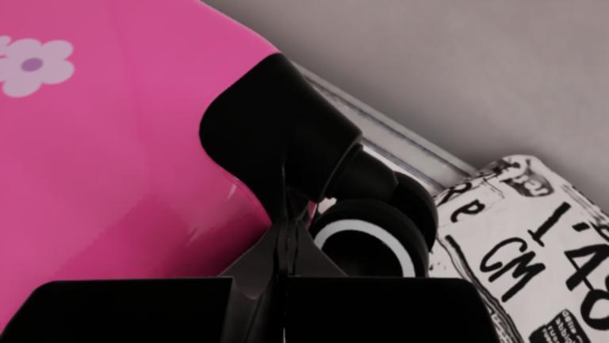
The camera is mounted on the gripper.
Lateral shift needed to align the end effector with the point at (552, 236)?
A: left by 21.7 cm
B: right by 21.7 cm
B: right by 21.7 cm
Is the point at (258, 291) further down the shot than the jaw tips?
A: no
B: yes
B: yes
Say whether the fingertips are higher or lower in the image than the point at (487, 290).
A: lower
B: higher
B: higher
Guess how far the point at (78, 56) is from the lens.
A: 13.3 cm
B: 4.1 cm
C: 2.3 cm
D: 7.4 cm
A: 13.3 cm
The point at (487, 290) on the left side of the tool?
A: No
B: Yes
A: No
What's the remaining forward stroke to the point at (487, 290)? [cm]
2.2 cm
